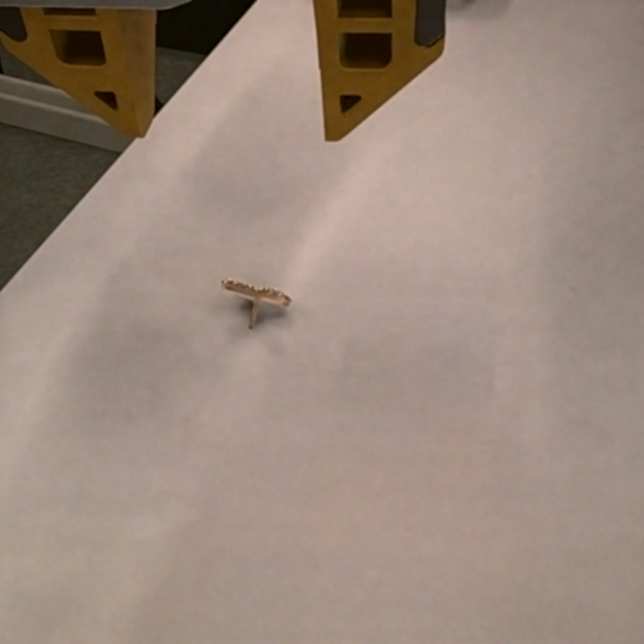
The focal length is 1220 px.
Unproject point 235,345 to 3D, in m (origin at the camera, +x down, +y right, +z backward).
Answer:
(0.005, -0.020, -0.281)

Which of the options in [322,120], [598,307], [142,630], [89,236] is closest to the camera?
[142,630]

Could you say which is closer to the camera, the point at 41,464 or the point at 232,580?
the point at 232,580

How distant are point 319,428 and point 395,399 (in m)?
0.019

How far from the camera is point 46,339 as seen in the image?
0.283 m

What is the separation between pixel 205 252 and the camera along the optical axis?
1.006 feet

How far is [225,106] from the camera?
35.8cm

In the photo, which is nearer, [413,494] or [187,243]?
[413,494]

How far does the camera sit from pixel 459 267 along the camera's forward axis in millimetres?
302

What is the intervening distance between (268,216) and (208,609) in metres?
0.122

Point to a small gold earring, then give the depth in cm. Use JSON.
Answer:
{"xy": [235, 285], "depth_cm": 28.1}

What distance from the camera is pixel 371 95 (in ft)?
0.829

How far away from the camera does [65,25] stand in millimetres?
244

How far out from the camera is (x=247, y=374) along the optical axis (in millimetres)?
274

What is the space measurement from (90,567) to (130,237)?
10.3 centimetres

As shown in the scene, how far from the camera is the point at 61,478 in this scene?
0.251 m

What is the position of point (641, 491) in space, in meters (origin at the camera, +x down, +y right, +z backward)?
(0.034, 0.065, -0.247)

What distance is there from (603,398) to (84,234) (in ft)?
0.447
